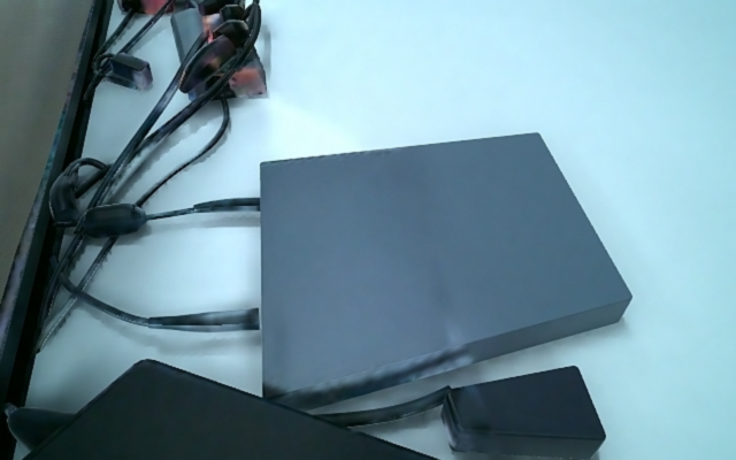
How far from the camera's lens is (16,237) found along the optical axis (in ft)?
0.982

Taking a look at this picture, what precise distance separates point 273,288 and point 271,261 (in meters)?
0.016

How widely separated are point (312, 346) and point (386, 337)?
0.032 m

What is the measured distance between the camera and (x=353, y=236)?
0.300 metres

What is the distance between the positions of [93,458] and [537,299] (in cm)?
19.1

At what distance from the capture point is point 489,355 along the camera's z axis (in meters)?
0.273

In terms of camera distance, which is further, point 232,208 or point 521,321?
point 232,208

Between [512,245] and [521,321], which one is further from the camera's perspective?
[512,245]

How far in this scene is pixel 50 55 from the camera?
422 millimetres

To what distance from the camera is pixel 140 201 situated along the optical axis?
0.337m

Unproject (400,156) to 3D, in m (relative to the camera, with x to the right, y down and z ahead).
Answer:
(0.019, -0.042, 0.347)

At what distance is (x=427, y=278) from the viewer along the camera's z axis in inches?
11.12

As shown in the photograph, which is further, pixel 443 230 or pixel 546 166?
pixel 546 166

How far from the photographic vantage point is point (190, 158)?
0.363 meters

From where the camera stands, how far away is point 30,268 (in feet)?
0.969

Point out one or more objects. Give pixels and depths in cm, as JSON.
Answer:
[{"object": "small computer", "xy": [528, 258], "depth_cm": 29.5}, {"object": "black plug", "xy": [128, 68], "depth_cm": 41.3}, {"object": "black box", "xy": [566, 416], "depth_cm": 23.6}]

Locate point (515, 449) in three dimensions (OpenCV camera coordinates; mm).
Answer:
(59, 87, 239)

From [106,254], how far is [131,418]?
0.419 ft
